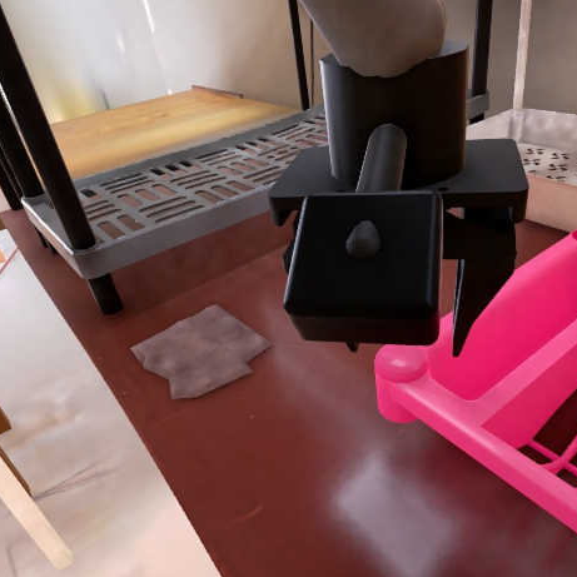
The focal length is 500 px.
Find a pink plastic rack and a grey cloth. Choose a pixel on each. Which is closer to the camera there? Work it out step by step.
Pink plastic rack: at (392, 371), depth ~ 26.9 cm
Grey cloth: at (183, 349), depth ~ 41.1 cm
Compare the depths: 26.9 < 41.1
Closer to the camera: pink plastic rack
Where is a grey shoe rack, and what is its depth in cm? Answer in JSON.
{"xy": [60, 233], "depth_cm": 48.7}
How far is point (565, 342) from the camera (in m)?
0.281
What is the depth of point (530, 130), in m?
0.708
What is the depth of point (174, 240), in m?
0.478
